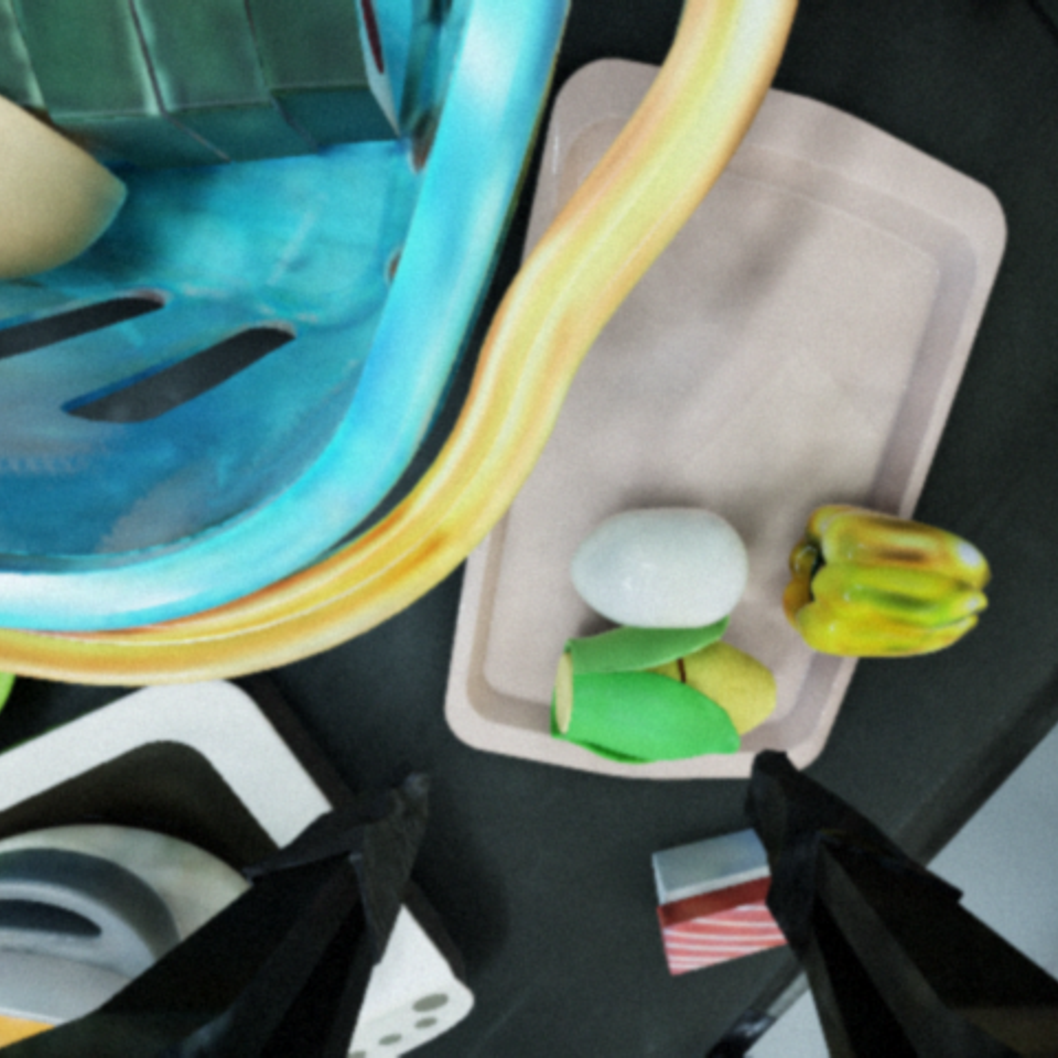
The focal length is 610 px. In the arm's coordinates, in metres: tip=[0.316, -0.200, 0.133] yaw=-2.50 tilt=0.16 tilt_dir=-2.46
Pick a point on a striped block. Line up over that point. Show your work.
Striped block: at (684, 931)
Where the gripper would land: (548, 593)
Gap right in the image ~ 0.046 m
Gap up in the image ~ -0.128 m
Image right, in the arm's axes = (cos(yaw), sin(yaw)) = (cos(-2.50), sin(-2.50)) = (-0.801, -0.598)
Image up, in the arm's axes = (-sin(yaw), cos(yaw)) = (0.598, -0.801)
Move = gap right * image right + gap up * image up = 0.046 * (-0.801, -0.598) + (-0.128) * (0.598, -0.801) = (-0.113, 0.075) m
Goal = tip + move = (0.316, -0.200) + (-0.113, 0.075) = (0.203, -0.125) m
Length of the move = sqrt((-0.113)**2 + 0.075**2) = 0.136 m
Lined up to begin with (within 0.02 m)? 0.136 >= 0.02, so no
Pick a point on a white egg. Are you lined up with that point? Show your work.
White egg: at (691, 545)
Where the gripper would land: (548, 593)
Gap right in the image ~ 0.040 m
Gap up in the image ~ 0.027 m
Image right, in the arm's axes = (cos(yaw), sin(yaw)) = (cos(-2.50), sin(-2.50)) = (-0.801, -0.598)
Image up, in the arm's axes = (-sin(yaw), cos(yaw)) = (0.598, -0.801)
Move = gap right * image right + gap up * image up = 0.040 * (-0.801, -0.598) + 0.027 * (0.598, -0.801) = (-0.016, -0.046) m
Goal = tip + move = (0.316, -0.200) + (-0.016, -0.046) = (0.300, -0.246) m
Length of the move = sqrt((-0.016)**2 + (-0.046)**2) = 0.049 m
Lined up (within 0.02 m)? 0.049 >= 0.02, so no
